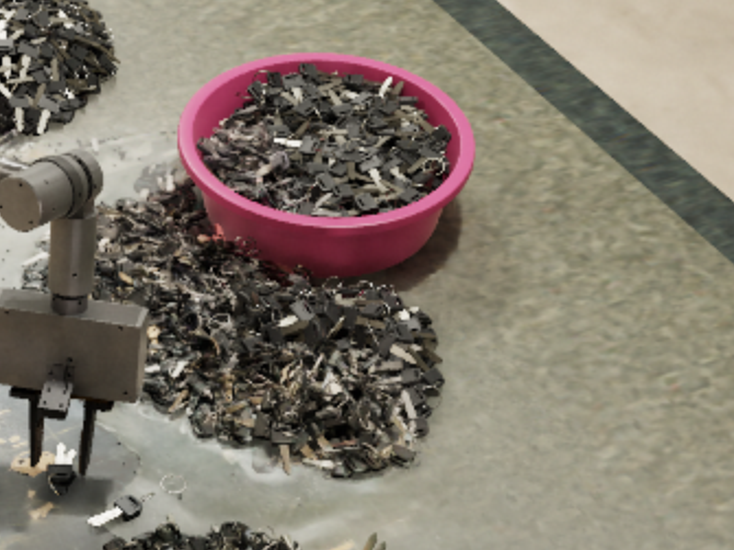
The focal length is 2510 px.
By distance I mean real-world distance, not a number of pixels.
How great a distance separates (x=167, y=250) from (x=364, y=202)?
219 millimetres

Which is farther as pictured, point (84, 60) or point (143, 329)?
point (84, 60)

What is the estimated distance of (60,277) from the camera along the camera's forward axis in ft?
7.725

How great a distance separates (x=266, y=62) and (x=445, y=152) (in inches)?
9.61

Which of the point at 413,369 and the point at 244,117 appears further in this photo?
the point at 244,117

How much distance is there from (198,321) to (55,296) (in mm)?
273

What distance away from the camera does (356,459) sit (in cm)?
250.9

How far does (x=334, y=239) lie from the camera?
269.4cm

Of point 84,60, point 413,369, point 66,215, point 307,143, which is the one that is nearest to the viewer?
point 66,215

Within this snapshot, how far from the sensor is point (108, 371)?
2389 millimetres

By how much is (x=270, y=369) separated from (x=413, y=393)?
0.149 meters

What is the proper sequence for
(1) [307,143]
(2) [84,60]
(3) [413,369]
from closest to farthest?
(3) [413,369] < (1) [307,143] < (2) [84,60]

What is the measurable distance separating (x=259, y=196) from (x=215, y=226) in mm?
65

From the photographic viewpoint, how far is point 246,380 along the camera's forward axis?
2.565 meters

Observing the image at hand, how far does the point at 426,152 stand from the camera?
278.6cm

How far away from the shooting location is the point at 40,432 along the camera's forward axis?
244.7cm

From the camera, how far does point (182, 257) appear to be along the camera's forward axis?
2.701 metres

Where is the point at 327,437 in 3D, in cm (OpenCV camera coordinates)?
(-4.0, 16.5, 254.3)

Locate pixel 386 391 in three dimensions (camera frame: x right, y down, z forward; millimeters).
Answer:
(20, 119, 2578)

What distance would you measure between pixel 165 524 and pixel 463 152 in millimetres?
616

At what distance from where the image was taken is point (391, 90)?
287.5 centimetres

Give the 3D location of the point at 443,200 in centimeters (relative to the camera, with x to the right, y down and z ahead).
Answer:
(8.3, -8.1, 271.1)

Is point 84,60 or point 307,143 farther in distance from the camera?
point 84,60
